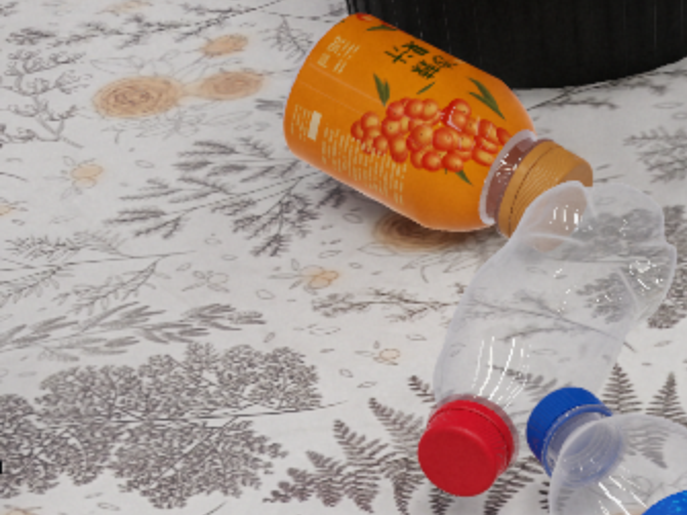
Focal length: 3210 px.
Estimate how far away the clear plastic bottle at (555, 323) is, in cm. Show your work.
Real size ~ 6.0 cm
Endpoints: (478, 268), (615, 365)
Apparent size = sqrt((615 - 478)**2 + (365 - 268)**2) = 168 px
Distance from the camera = focal length * real size / apparent size = 3210 * 6.0 / 168 = 114.6 cm
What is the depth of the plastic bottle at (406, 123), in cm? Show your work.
Real size ~ 10.2 cm
Endpoints: (298, 65), (520, 184)
Apparent size = sqrt((520 - 298)**2 + (184 - 65)**2) = 252 px
Distance from the camera = focal length * real size / apparent size = 3210 * 10.2 / 252 = 129.9 cm
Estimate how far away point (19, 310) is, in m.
1.25
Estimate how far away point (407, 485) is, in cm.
113.3
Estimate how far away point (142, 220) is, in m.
1.30
